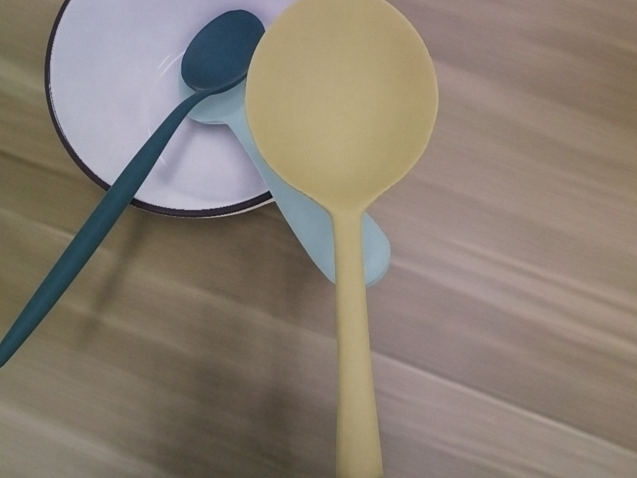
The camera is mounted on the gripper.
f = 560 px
| which nearer the dark teal spoon @ (225, 64) or the spot at pixel (139, 195) | the spot at pixel (139, 195) |
| depth at the yellow spoon @ (341, 107) | 12.5 cm |
| greater camera distance (the spot at pixel (445, 30), the spot at pixel (322, 141)) | the spot at pixel (445, 30) |
| range to the spot at pixel (553, 214) | 25.2 cm |
| the spot at pixel (334, 345) camera depth | 24.7 cm |
| Euclidean the dark teal spoon @ (225, 64)–the yellow spoon @ (341, 107) | 14.0 cm |
